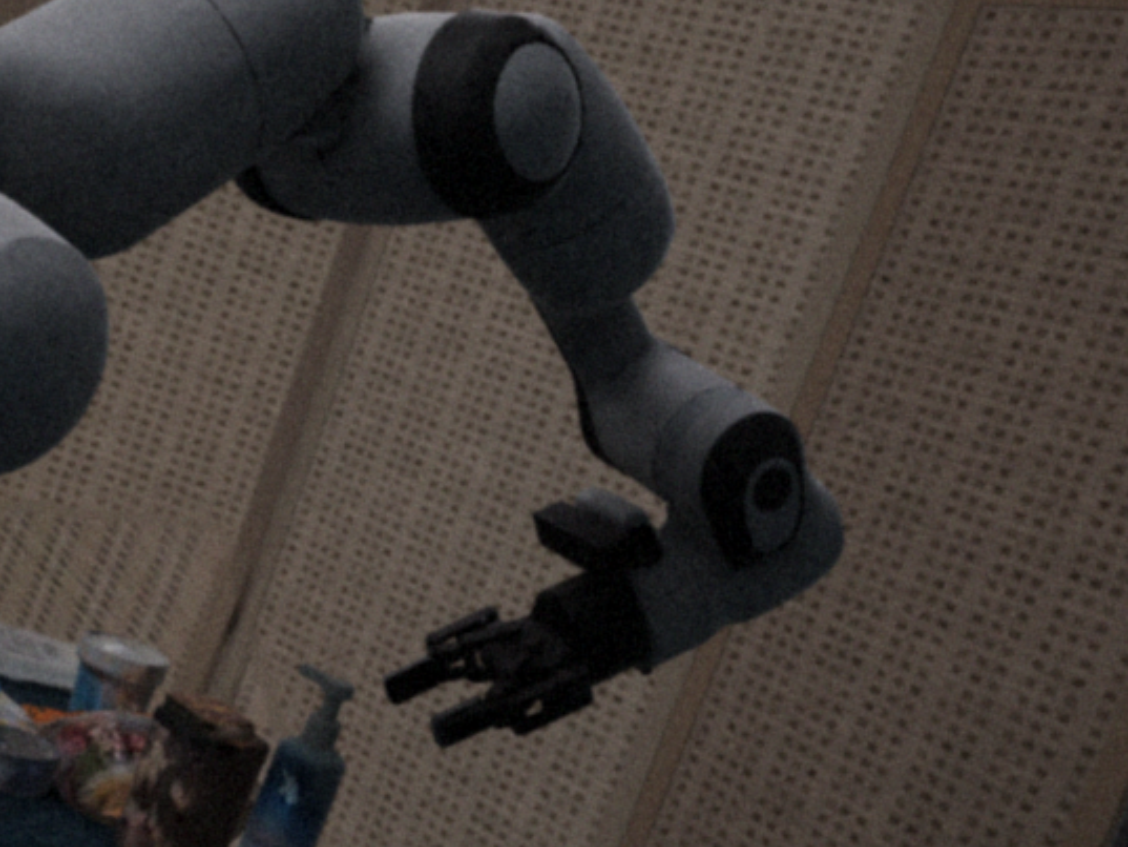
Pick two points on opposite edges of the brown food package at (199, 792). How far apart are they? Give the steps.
Real span: about 8.1 cm
Opposite edges: (134, 771), (245, 808)
Apparent span = sqrt((245 - 134)^2 + (808 - 771)^2) = 117 px
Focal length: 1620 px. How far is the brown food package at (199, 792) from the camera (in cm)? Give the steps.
Distance = focal length * real span / apparent span = 1620 * 8.1 / 117 = 112.2 cm
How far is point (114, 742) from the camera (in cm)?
119.3
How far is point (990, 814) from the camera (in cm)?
144.5
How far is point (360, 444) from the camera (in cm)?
209.4
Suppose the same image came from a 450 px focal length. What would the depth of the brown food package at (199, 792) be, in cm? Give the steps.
Distance = focal length * real span / apparent span = 450 * 8.1 / 117 = 31.2 cm
